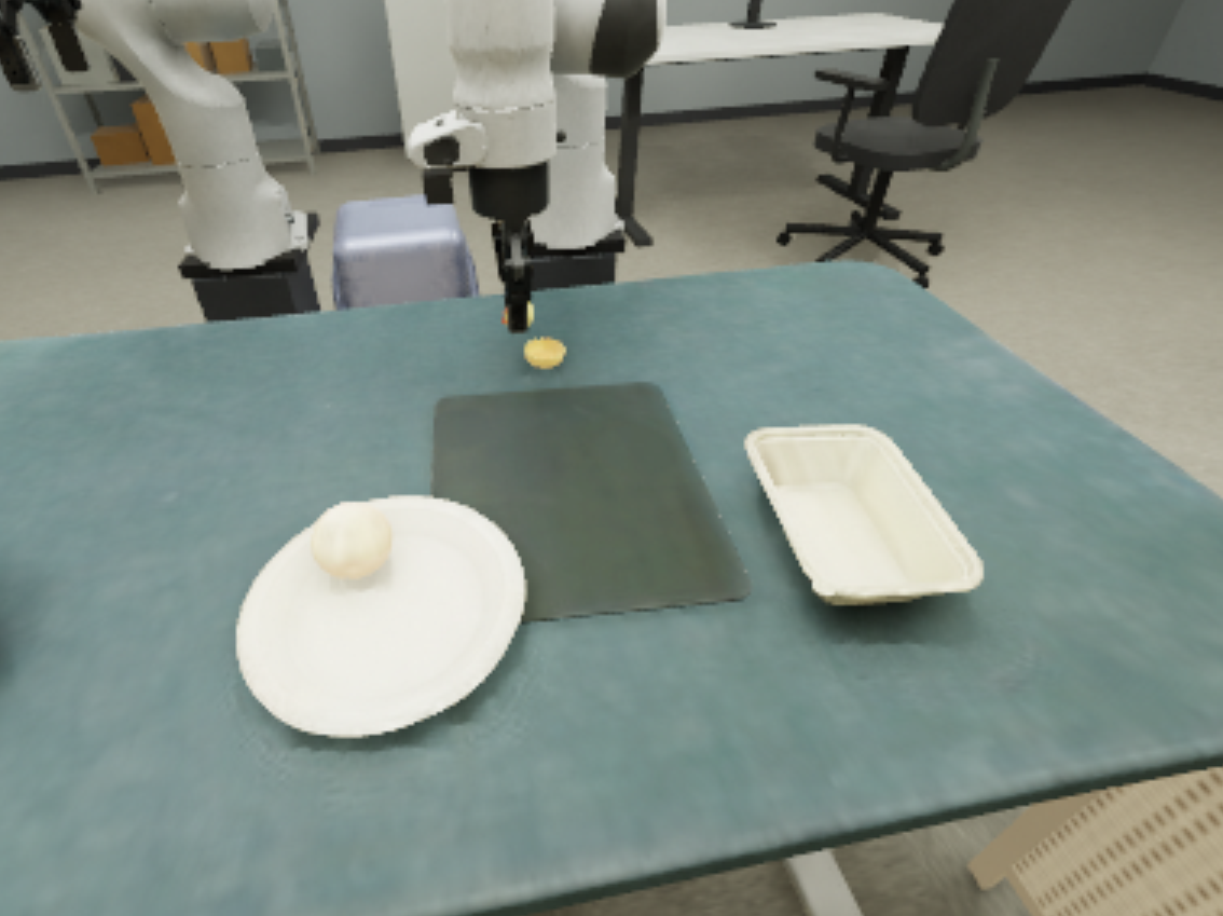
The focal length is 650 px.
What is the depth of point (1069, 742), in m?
0.397
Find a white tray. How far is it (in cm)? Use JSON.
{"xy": [871, 538], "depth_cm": 52.7}
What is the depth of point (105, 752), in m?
0.410
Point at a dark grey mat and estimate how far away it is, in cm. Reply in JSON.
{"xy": [639, 532], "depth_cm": 53.8}
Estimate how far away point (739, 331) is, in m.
0.796
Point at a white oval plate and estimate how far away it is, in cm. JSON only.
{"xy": [457, 597], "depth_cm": 48.9}
